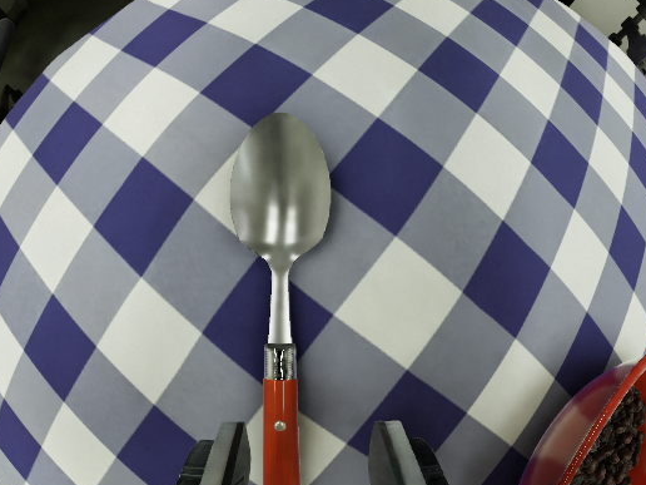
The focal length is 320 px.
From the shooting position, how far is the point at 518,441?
12.9cm

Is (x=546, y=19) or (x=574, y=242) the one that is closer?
(x=574, y=242)

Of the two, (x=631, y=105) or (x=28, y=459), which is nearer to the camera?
(x=28, y=459)

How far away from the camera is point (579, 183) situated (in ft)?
0.52

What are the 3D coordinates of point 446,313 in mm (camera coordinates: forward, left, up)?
(139, -57, -32)

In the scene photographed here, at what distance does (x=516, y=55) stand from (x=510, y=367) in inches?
7.81

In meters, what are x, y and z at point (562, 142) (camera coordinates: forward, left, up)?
(0.162, -0.153, 0.066)

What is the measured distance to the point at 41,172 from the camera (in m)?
0.14

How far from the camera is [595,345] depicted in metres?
0.14

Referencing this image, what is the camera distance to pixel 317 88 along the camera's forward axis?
0.507ft

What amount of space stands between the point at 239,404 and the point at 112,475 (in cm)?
9.0

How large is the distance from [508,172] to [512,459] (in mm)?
155

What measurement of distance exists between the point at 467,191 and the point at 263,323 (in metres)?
0.12

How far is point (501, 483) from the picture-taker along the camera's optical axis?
12.4 cm

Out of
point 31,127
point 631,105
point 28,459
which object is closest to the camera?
point 28,459

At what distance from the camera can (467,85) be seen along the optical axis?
16.2cm

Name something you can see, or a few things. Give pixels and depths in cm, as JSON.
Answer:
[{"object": "spoon", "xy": [262, 177], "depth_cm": 13.4}]

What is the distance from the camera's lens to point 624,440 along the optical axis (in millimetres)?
107
